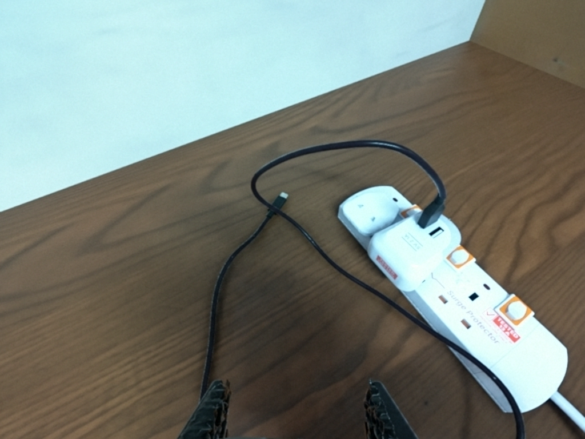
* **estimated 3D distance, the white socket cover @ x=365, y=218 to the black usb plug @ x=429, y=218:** 6.6 cm
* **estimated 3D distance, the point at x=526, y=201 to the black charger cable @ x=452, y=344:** 20.5 cm
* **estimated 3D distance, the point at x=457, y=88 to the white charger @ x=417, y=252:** 35.5 cm
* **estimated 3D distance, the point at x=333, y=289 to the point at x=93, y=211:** 28.3 cm
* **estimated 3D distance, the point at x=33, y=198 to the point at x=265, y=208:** 28.1 cm
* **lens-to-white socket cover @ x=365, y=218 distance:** 26.0 cm
